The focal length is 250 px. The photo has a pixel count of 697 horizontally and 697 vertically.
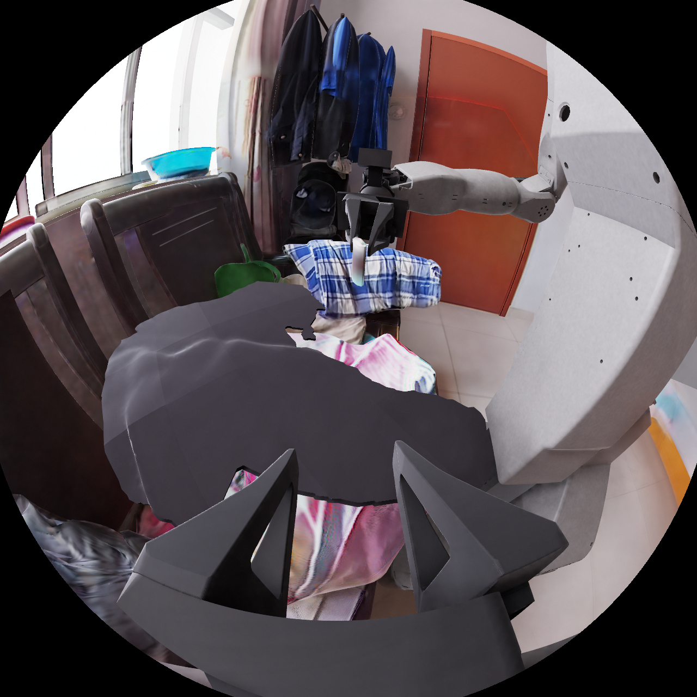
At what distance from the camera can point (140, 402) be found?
201 millimetres

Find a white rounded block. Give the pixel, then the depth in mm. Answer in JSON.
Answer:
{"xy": [359, 249], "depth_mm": 276}

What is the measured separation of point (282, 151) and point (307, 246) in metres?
0.550

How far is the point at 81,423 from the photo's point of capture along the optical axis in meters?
0.260

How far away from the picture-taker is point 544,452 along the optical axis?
0.797 ft

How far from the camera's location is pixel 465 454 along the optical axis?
199 millimetres

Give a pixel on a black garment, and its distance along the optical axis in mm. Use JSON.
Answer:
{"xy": [338, 142], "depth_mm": 921}

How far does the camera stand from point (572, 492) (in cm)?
31.0

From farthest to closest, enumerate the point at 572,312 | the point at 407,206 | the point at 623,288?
the point at 407,206
the point at 572,312
the point at 623,288

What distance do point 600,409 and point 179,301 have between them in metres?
0.837

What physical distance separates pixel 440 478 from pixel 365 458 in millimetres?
139

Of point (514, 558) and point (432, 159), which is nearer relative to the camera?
point (514, 558)

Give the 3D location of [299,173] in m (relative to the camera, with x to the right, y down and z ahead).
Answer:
(-0.257, -0.919, 1.096)

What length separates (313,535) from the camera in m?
0.197

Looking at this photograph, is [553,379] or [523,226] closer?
[553,379]

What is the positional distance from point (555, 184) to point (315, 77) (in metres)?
1.109

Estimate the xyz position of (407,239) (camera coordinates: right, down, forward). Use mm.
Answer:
(409, -758, 1623)

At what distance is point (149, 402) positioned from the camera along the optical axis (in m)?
0.202

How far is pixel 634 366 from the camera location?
0.434 feet
